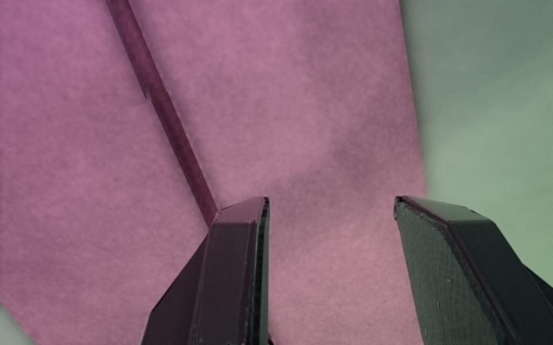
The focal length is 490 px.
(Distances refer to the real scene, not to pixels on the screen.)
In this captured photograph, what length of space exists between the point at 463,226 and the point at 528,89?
158 millimetres

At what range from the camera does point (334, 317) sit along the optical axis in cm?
22.7

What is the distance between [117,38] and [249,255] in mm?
107

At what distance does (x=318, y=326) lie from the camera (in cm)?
22.8

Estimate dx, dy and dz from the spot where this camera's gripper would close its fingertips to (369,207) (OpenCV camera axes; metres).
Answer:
(0.027, 0.007, 0.095)

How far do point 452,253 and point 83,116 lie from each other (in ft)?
0.422

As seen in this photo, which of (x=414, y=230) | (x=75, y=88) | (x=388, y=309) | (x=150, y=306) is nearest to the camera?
(x=414, y=230)

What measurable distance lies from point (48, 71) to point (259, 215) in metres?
0.102

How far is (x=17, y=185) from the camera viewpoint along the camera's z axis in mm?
164

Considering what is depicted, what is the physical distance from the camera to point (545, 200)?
0.777ft

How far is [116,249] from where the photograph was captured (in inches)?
7.25

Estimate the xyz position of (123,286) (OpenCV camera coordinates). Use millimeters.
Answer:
(-60, 45, 193)

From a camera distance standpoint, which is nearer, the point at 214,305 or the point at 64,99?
the point at 214,305

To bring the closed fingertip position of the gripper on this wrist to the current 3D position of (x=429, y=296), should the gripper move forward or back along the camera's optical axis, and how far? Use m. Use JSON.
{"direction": "back", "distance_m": 0.024}

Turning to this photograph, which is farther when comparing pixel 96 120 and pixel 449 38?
pixel 449 38

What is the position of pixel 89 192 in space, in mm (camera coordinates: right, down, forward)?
(-66, 7, 171)

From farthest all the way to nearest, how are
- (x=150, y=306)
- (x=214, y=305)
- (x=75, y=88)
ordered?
(x=150, y=306), (x=75, y=88), (x=214, y=305)

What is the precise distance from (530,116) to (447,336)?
0.168 meters

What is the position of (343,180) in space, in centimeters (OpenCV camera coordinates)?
(2.7, 0.3, 19.4)

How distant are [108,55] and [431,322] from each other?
0.122 metres

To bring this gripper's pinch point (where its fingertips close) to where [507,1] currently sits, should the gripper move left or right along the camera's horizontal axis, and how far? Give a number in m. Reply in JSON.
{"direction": "right", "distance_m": 0.076}

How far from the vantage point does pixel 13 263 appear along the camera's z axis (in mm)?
177

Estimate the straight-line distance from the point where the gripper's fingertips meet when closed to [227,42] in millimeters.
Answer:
77

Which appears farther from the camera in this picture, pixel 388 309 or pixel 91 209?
pixel 388 309

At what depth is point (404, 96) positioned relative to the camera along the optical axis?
0.602 feet

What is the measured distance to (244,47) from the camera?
160mm

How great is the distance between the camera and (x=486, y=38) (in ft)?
0.622
